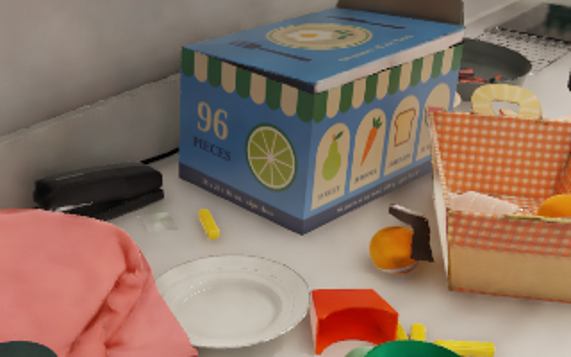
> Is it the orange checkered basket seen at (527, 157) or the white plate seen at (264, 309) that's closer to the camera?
The white plate.
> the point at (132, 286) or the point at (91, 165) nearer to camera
The point at (132, 286).
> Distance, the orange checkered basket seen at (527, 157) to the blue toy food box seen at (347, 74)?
0.264 m.
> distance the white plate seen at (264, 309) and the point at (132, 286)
0.124 m.
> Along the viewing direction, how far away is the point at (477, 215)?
0.836 m.
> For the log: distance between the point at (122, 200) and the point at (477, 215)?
0.393 m.
